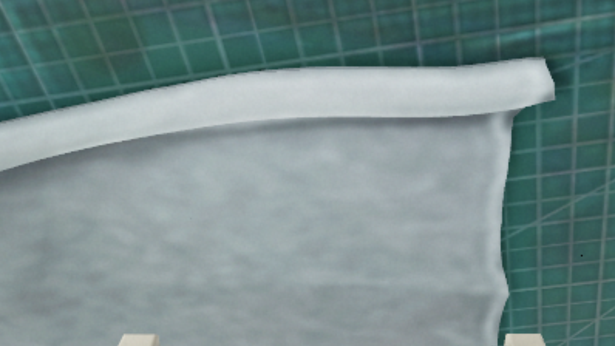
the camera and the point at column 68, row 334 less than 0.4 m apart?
Yep.
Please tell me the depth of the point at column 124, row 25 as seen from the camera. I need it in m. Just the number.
0.184
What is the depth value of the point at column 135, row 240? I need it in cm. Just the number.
23.2
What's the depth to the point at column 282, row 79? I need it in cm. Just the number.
18.7
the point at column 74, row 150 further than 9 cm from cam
Yep.
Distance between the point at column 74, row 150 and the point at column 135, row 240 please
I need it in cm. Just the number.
4.2
